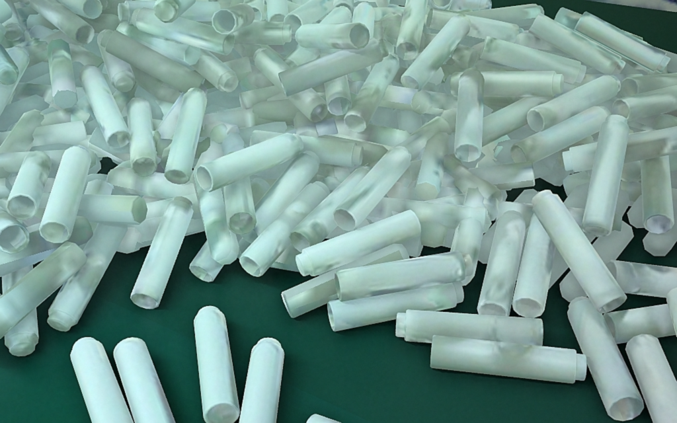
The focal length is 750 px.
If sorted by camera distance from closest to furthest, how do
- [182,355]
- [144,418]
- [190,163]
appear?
[144,418], [182,355], [190,163]

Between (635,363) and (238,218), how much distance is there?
24.9 centimetres

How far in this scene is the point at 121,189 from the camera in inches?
21.18

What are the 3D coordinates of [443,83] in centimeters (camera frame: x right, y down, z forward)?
(8.9, -10.8, 63.6)

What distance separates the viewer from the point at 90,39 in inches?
24.45

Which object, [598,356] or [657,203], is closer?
[598,356]

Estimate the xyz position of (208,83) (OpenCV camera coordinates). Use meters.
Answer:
(-0.103, -0.102, 0.597)

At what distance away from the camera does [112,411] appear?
14.62 inches

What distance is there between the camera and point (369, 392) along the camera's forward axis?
401mm

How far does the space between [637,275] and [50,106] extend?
1.434 feet

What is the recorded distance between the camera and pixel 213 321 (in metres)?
0.427

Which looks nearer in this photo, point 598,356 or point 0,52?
point 598,356

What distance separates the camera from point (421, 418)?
15.16 inches

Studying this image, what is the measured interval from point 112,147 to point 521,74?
0.304m

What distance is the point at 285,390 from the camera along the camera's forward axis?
1.328ft

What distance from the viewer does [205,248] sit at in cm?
48.4

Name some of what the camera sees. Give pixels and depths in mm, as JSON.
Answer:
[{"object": "white plastic tube", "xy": [210, 344], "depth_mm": 410}, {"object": "heaped white casing", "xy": [573, 248], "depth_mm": 435}]

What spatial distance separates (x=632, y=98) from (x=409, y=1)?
19.4 cm
